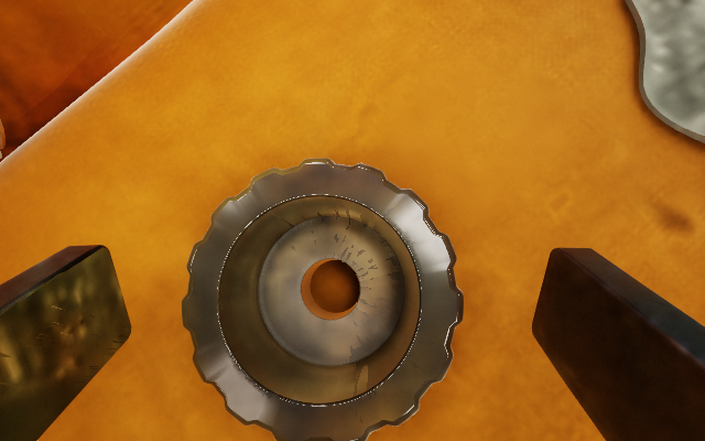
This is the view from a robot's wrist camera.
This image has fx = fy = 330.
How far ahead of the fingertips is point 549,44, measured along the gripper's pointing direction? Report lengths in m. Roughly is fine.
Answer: 0.05 m
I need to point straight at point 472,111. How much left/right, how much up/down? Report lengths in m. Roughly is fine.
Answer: right by 0.04 m, up by 0.03 m
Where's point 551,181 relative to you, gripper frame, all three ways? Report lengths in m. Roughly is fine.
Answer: right by 0.06 m, up by 0.01 m, forward by 0.02 m
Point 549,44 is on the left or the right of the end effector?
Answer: right
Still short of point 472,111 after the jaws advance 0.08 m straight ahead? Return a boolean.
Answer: false
